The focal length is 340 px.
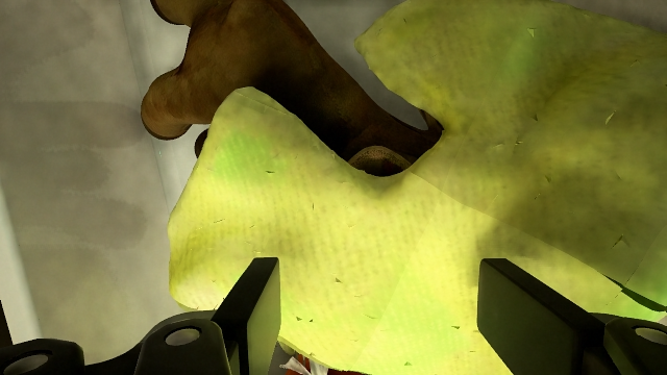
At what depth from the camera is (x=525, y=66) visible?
0.096 meters

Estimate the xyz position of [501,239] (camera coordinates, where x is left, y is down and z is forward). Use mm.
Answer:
(-49, 15, 99)

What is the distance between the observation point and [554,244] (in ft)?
0.304

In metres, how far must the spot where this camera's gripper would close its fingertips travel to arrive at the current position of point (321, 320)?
0.028

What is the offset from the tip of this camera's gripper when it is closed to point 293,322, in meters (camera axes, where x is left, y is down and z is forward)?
(0.028, 0.019, 0.020)

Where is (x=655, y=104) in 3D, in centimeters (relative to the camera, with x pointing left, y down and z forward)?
(-7.4, -1.9, 7.7)

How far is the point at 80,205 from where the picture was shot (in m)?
0.160

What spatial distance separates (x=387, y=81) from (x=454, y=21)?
0.027 m

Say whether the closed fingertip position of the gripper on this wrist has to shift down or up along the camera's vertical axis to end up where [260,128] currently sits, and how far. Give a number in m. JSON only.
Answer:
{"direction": "up", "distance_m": 0.049}

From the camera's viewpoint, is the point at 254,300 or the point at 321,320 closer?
the point at 254,300

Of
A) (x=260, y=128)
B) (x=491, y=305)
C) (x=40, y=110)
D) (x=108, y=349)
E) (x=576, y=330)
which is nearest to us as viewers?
(x=576, y=330)

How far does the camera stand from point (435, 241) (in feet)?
0.341

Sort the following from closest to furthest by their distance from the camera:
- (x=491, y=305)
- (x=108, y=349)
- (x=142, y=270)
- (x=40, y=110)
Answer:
(x=491, y=305) → (x=40, y=110) → (x=108, y=349) → (x=142, y=270)

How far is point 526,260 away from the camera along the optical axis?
0.098 m

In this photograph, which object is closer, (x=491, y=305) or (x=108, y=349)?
(x=491, y=305)

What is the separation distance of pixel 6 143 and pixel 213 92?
8.1 cm

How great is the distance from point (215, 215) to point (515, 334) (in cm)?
10.0

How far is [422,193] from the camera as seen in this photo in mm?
104

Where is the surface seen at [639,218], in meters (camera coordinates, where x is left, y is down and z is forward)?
(-0.075, 0.008, 0.083)

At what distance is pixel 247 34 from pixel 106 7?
0.125 m

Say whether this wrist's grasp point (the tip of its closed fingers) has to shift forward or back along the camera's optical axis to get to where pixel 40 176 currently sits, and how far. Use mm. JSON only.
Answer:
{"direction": "forward", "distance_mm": 42}

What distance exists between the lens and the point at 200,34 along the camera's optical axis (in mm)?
134

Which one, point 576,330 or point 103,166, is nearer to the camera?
point 576,330

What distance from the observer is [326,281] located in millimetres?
113

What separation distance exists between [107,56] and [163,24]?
41 millimetres

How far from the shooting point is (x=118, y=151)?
0.608 feet

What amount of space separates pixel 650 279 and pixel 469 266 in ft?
0.137
